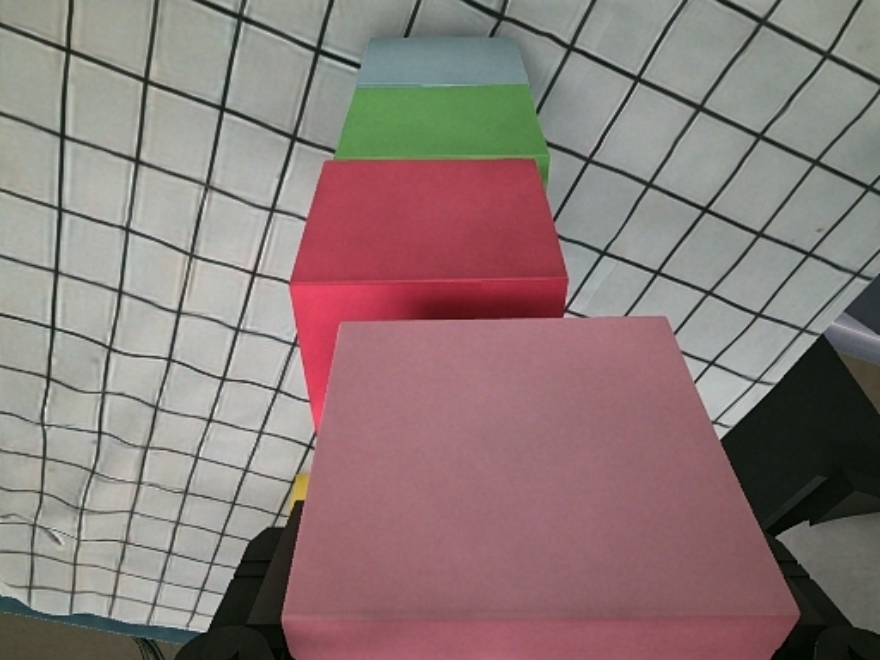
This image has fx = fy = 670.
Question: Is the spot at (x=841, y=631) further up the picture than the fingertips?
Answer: no

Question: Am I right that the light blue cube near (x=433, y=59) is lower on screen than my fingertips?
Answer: no

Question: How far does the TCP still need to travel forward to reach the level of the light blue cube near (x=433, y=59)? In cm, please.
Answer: about 20.7cm

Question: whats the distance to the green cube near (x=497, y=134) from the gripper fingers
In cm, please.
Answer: about 15.1cm

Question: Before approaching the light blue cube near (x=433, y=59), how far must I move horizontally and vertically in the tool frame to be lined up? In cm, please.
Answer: 1.6cm left, then 11.1cm up

